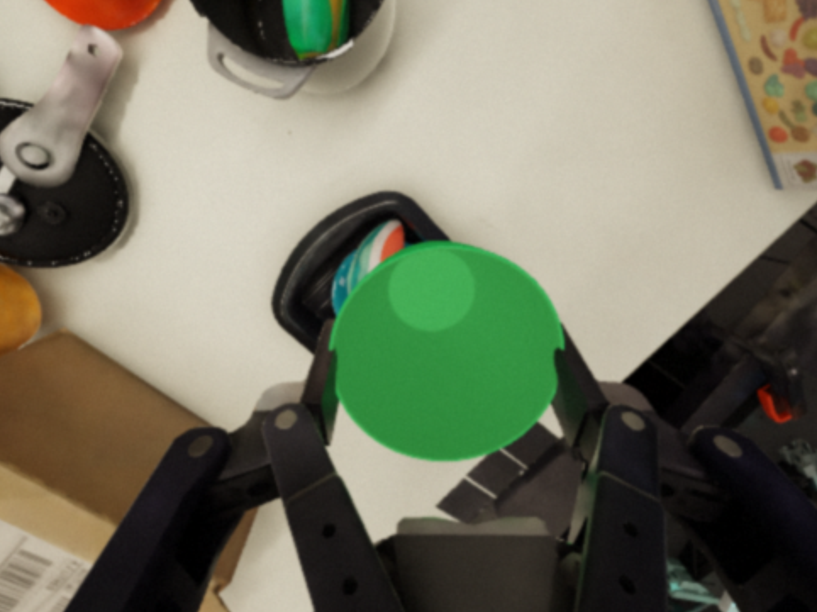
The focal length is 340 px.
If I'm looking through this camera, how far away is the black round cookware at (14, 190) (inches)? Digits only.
9.5
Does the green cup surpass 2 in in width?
Yes.
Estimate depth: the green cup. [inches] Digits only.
7.3
